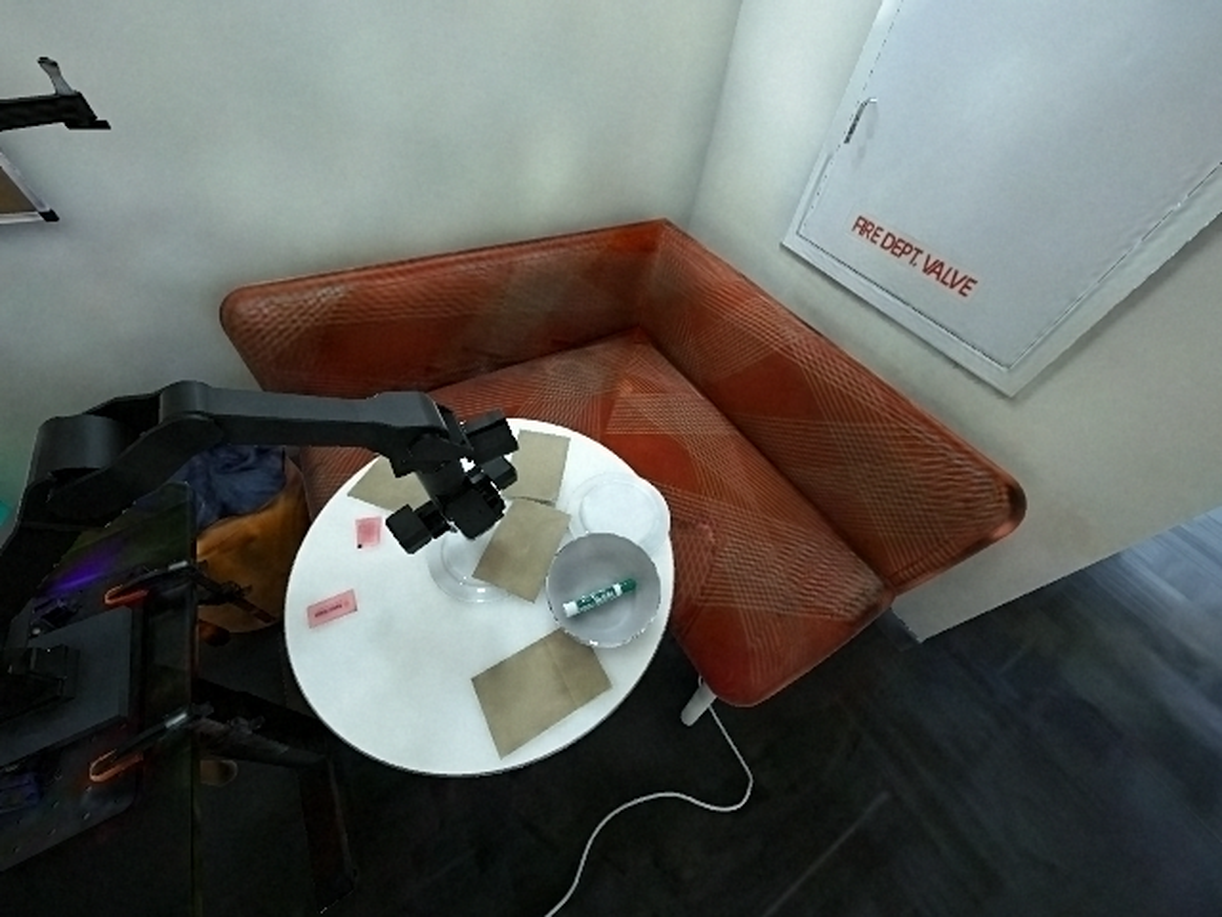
**For my lab report, what is the width of the grey bowl at [606, 562]?**
17.2 cm

